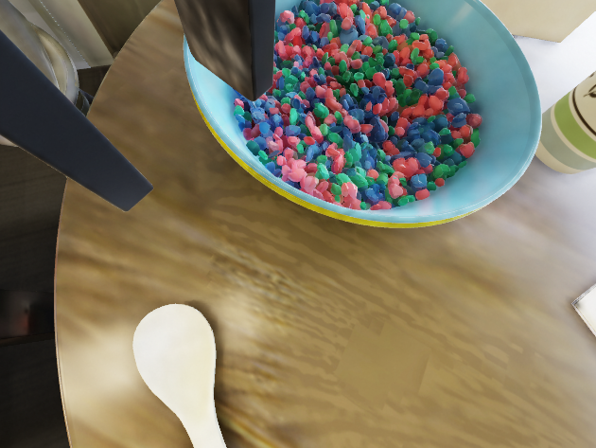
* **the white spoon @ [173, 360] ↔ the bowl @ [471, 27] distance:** 25.5 cm.
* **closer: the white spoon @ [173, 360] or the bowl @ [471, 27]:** The white spoon.
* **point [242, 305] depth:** 13.6 cm.
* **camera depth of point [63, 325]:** 12.2 cm.
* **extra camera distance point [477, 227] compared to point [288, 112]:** 4.3 cm.
